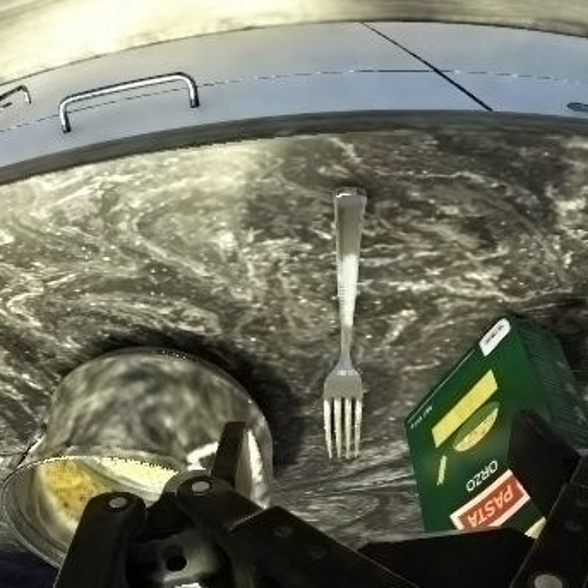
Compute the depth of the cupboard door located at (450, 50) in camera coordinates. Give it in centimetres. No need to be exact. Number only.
52
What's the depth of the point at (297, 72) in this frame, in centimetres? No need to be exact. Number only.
42
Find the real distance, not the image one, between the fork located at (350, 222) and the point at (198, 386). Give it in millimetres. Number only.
122
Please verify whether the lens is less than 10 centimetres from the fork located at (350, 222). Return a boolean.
False
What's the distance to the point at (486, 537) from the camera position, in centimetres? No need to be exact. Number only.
9
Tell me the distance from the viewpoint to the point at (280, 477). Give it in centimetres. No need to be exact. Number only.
39
